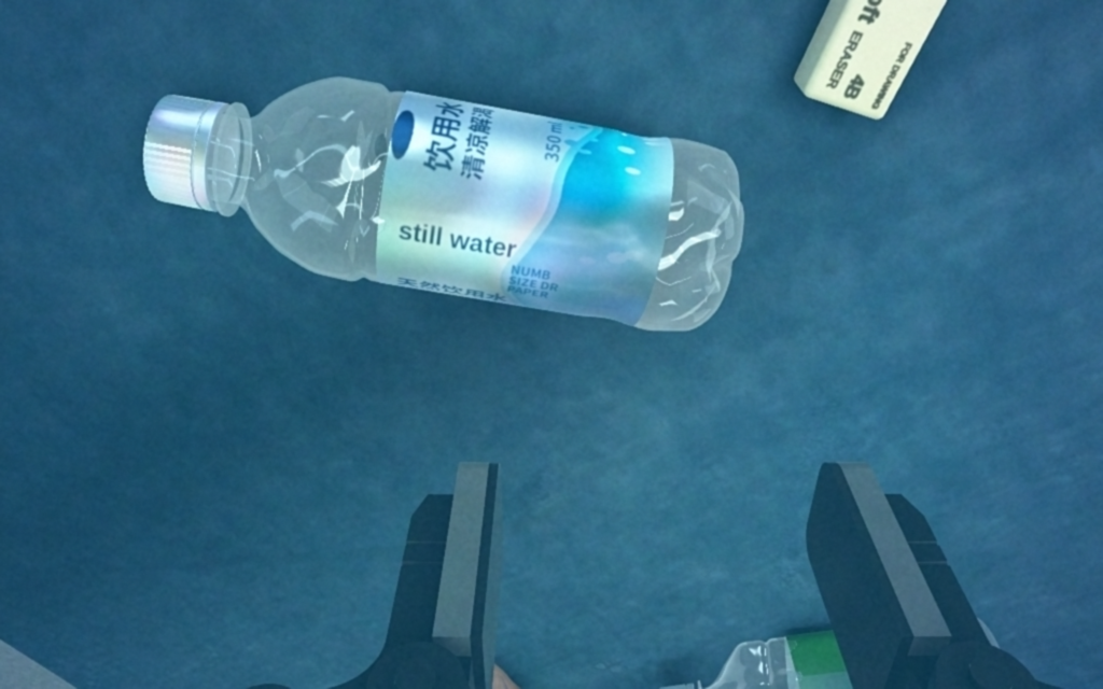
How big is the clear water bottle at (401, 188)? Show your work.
Actual span ≈ 14.8 cm
Edges: (209, 153), (738, 250)
Span in the image = sqrt((738 - 209)^2 + (250 - 153)^2) = 538 px
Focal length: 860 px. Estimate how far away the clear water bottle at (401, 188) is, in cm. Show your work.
Depth = focal length * actual span / span in the image = 860 * 14.8 / 538 = 23.7 cm
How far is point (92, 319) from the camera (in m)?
0.312
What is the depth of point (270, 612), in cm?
40.4
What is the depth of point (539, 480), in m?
0.356
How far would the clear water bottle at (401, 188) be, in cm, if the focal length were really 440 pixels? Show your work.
Depth = focal length * actual span / span in the image = 440 * 14.8 / 538 = 12.1 cm
